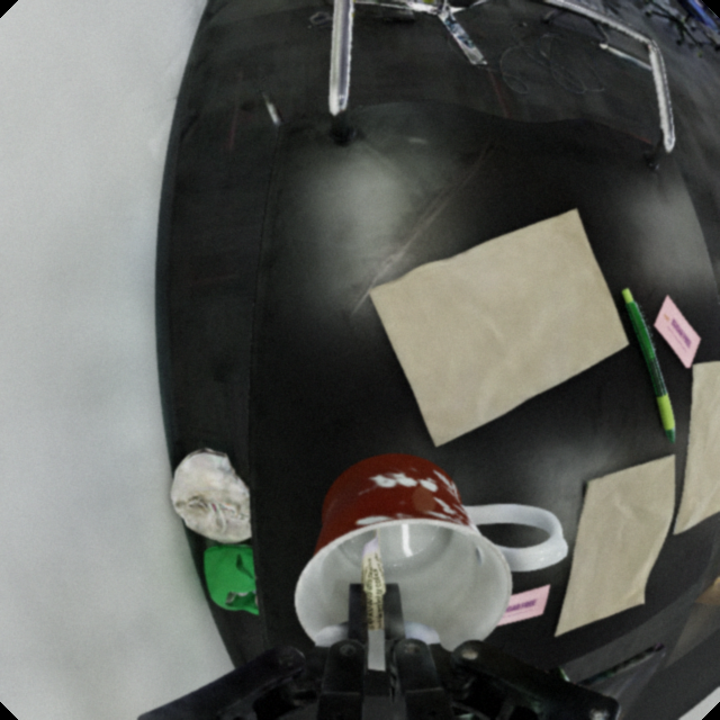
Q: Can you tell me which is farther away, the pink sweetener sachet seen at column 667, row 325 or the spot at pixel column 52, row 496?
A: spot at pixel column 52, row 496
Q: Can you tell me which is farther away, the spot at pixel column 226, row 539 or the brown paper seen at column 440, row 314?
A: spot at pixel column 226, row 539
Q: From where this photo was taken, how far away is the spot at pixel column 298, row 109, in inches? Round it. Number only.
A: 47
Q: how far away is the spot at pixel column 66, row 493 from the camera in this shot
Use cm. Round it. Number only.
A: 57
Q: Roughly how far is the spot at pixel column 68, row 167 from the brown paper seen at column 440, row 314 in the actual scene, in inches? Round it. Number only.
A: 41
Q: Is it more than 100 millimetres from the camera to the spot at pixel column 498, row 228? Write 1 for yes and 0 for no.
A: 1
